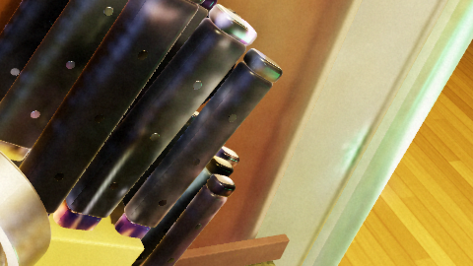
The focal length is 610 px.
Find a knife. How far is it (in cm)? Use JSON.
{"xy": [263, 70], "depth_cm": 25.4}
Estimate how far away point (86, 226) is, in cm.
27.9
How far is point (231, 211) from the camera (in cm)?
51.3
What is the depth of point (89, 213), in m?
0.273
